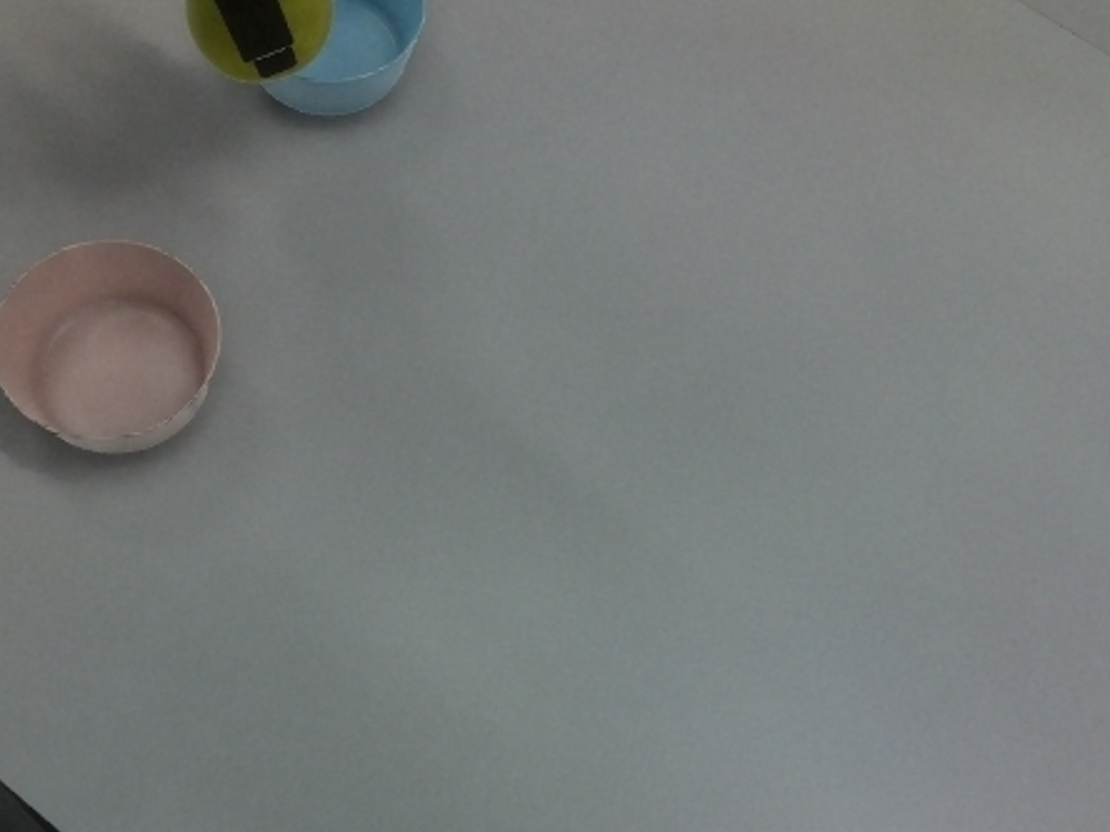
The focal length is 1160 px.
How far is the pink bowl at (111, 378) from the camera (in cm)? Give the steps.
Real span ≈ 12.3 cm
Edge pixels: (7, 292), (207, 392)
Span in pixels = √((207 − 7)² + (392 − 292)²) = 224 px
Distance from the camera = focal length × real span ÷ span in pixels = 1160 × 12.3 ÷ 224 = 63.7 cm
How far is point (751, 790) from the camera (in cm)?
59.8
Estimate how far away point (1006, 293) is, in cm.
71.0
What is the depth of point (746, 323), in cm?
69.1
